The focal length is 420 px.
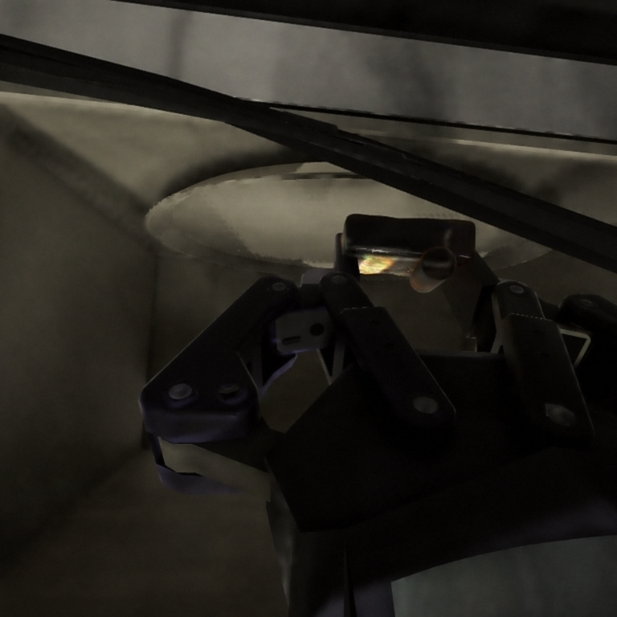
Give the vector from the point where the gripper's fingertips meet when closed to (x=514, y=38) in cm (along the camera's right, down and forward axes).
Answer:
(6.6, -11.4, 3.7)

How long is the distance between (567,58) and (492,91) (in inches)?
1.60

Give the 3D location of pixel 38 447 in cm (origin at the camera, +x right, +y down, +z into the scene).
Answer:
(-15.3, 7.9, 23.7)

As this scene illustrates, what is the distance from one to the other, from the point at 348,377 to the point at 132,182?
0.721ft

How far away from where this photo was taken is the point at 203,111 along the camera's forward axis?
0.086 meters

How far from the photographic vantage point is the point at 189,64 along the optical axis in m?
0.165

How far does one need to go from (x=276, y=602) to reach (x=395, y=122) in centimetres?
22.2

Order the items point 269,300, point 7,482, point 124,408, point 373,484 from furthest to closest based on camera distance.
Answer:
1. point 124,408
2. point 7,482
3. point 269,300
4. point 373,484

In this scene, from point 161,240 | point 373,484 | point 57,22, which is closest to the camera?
point 373,484

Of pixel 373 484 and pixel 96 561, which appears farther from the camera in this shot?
pixel 96 561

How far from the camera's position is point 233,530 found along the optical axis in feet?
0.883

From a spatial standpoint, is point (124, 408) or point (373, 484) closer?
point (373, 484)

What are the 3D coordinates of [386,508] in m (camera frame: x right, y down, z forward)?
(0.013, 0.033, 0.068)

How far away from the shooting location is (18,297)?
0.686 feet

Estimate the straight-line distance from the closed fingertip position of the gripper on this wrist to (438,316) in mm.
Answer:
352

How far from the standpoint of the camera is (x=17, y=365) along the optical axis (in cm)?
21.2

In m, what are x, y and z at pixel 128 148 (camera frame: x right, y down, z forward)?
(-0.090, -0.080, 0.210)

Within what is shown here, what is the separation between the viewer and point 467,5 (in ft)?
0.626

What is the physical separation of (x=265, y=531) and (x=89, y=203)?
248mm

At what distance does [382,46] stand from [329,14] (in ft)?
0.149

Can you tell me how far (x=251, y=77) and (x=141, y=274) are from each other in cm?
29.3

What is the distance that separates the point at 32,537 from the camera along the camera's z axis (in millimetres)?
237

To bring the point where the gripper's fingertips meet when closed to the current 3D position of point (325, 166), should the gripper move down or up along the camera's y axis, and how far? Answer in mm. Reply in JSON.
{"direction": "up", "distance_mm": 43}

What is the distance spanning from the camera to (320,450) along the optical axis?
79mm

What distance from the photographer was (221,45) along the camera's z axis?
0.548 feet

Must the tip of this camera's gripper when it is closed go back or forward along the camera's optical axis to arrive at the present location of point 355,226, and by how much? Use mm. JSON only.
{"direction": "back", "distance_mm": 37}

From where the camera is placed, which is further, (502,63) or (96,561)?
(96,561)
